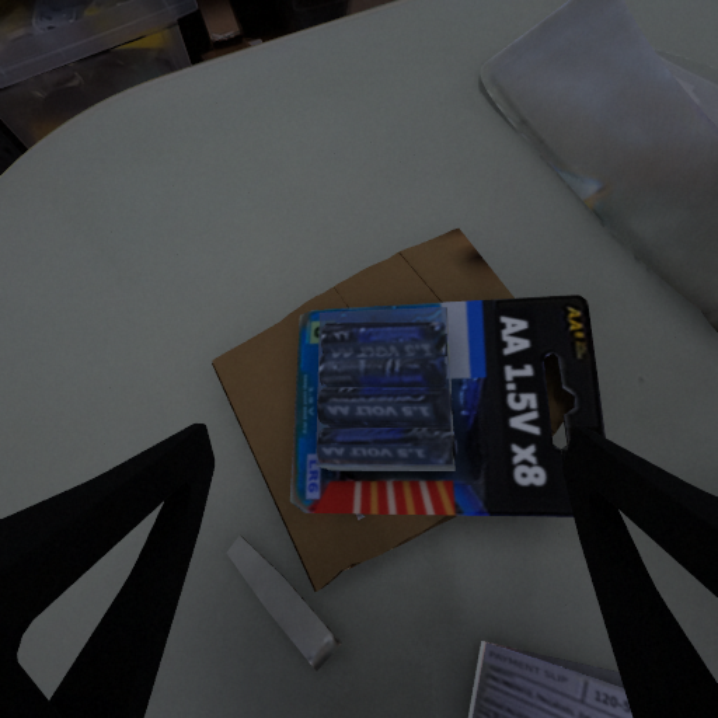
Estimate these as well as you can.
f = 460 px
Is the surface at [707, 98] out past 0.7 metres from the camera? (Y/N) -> N.
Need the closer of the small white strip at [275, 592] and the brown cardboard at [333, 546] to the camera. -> I'd say the brown cardboard.
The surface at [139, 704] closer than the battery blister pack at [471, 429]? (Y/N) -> Y.
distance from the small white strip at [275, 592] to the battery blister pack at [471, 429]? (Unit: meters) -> Approximately 0.121 metres.
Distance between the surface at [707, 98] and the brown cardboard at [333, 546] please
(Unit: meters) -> Just about 0.391 metres.
